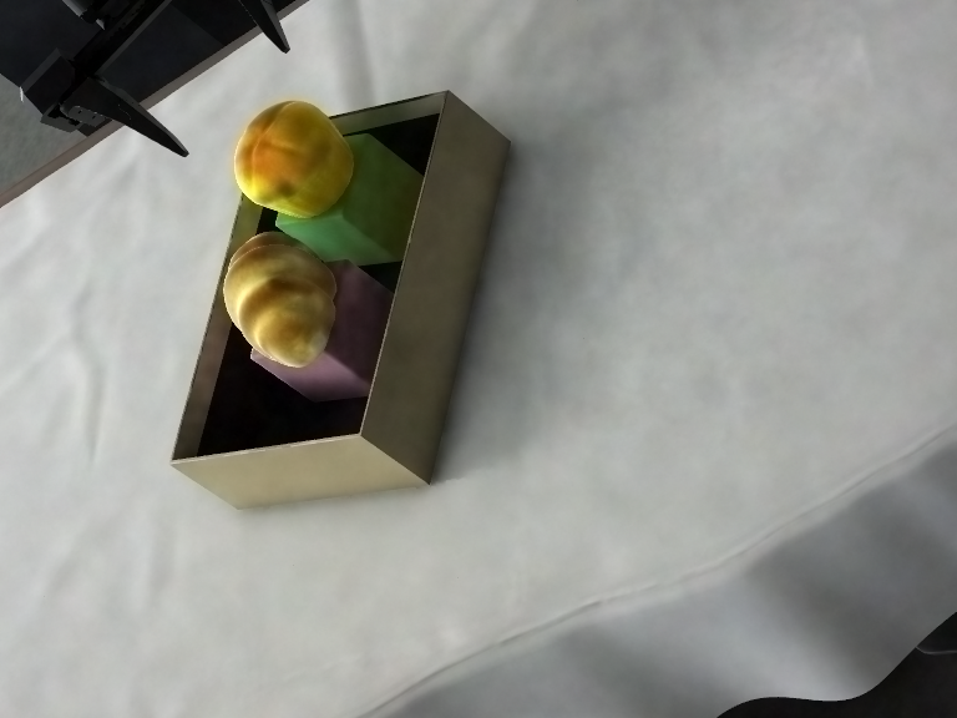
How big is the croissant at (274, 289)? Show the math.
True span: about 8.0 cm
Edge pixels: (236, 251), (326, 342)
Span in the image = sqrt((326 - 236)^2 + (342 - 251)^2) = 128 px
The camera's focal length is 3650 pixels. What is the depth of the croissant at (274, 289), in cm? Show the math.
Distance from the camera = focal length * true span / span in the image = 3650 * 8.0 / 128 = 228.1 cm
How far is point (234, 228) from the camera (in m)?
2.290
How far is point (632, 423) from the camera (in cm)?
208.4
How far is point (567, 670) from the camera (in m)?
2.061
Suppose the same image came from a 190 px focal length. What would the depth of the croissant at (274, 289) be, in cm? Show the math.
Distance from the camera = focal length * true span / span in the image = 190 * 8.0 / 128 = 11.9 cm
